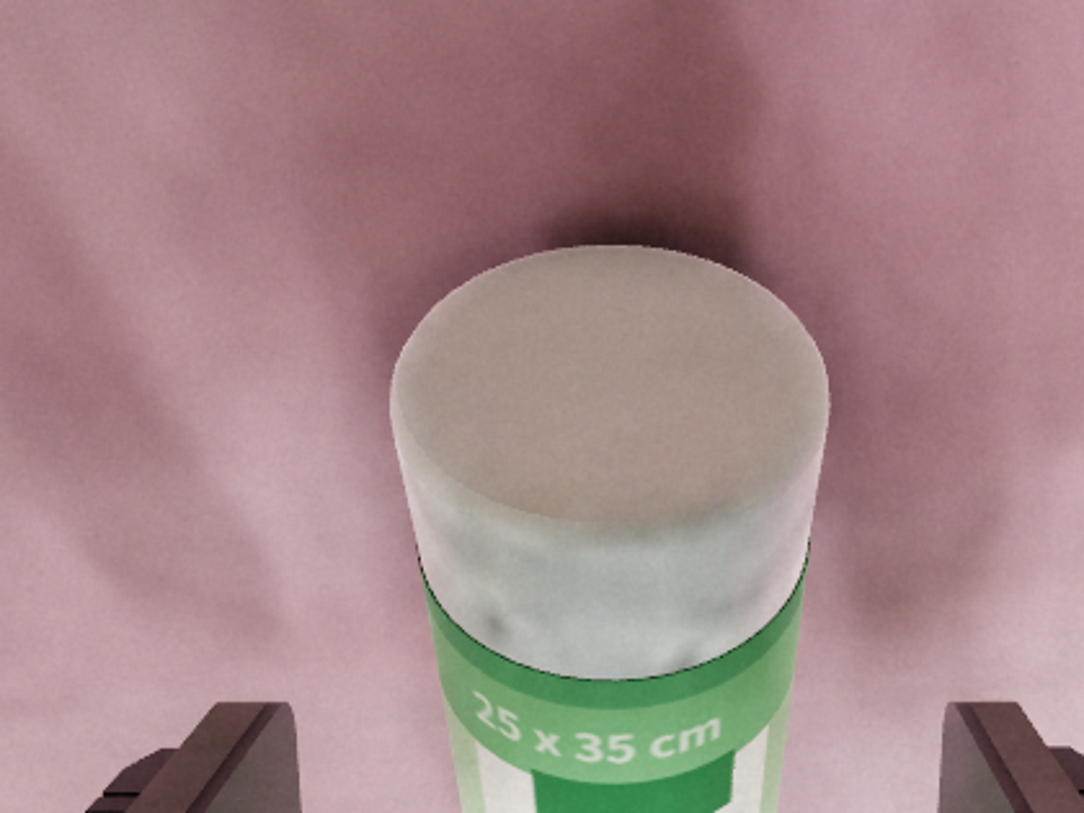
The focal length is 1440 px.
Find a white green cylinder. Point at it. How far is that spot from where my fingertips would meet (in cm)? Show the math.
Where the fingertips would meet: pixel (621, 785), depth ≈ 15.3 cm
White green cylinder: pixel (664, 692), depth ≈ 11.8 cm
Forward = object depth - fingertip depth = 11.8 - 15.3 = -3.5 cm
Right of the fingertips ≈ 0.6 cm
Down from the fingertips ≈ -1.3 cm
Straight-line distance = √(forward² + right² + down²) = √((-3.5)² + 0.6² + (-1.3)²) = 3.8 cm
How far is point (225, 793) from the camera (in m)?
0.126
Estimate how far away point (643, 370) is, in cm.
11.3
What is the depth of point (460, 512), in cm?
10.6
